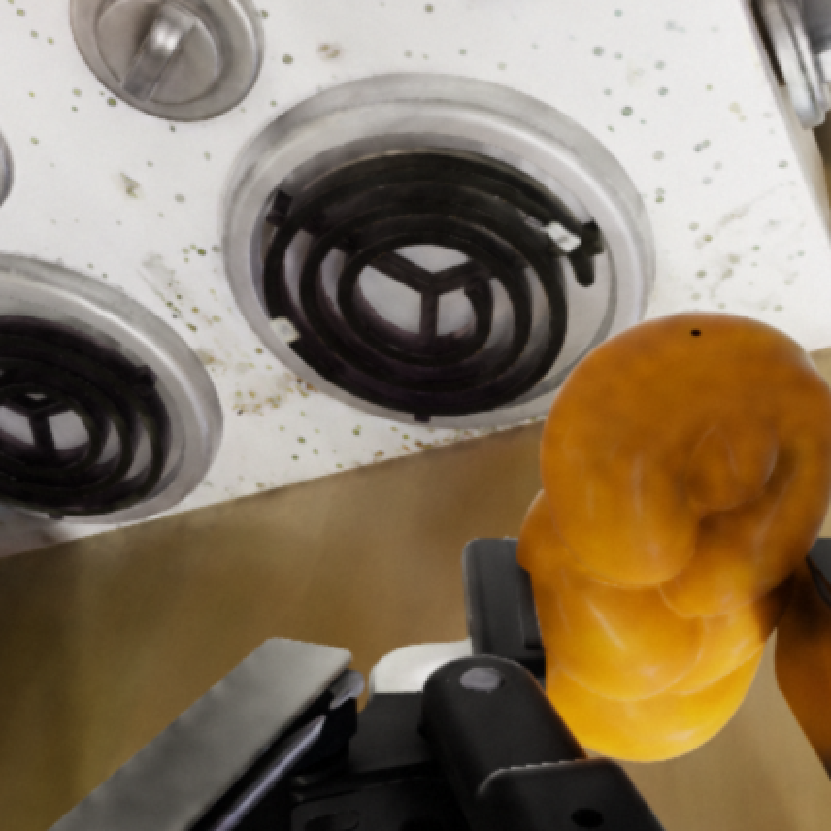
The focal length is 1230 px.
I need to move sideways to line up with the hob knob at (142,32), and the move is 105 millimetres to the left.
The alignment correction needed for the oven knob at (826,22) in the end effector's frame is 88 millimetres to the right and 77 millimetres up.
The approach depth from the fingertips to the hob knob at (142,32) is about 190 millimetres.
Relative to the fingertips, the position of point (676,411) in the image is higher.
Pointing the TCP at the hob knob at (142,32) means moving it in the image up.
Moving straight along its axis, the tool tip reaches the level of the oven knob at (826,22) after 224 millimetres.
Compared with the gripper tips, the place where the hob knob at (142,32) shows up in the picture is higher.
